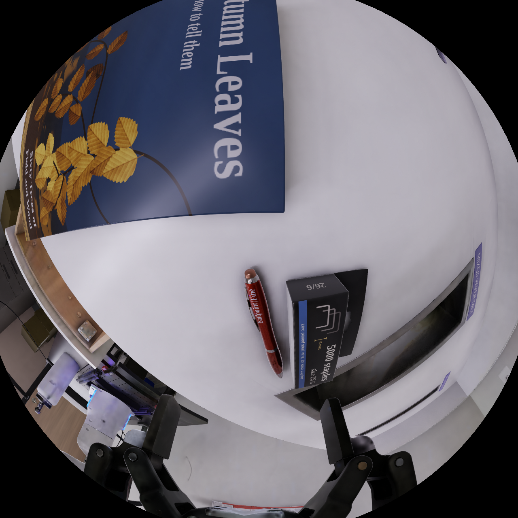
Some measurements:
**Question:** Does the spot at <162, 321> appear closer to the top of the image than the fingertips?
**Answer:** Yes.

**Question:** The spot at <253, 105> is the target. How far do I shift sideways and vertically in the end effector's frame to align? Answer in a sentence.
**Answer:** The sideways and vertical offset from the gripper's axis to the spot at <253, 105> is 0.003 m to the right and 0.149 m up.

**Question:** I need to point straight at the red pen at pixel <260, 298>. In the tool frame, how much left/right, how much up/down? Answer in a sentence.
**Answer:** The in-plane displacement from the gripper axis to the red pen at pixel <260, 298> amounts to 0.007 m to the right and 0.034 m up.

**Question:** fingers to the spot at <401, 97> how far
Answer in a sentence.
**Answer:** The gap from the gripper tips to the spot at <401, 97> is around 0.257 m.

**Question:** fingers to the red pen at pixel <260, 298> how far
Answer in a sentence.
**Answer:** The gap from the gripper tips to the red pen at pixel <260, 298> is around 0.066 m.

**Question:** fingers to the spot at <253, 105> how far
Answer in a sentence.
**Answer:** The gap from the gripper tips to the spot at <253, 105> is around 0.151 m.

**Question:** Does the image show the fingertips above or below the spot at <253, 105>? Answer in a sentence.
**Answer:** The fingertips appear below the spot at <253, 105> in the image.

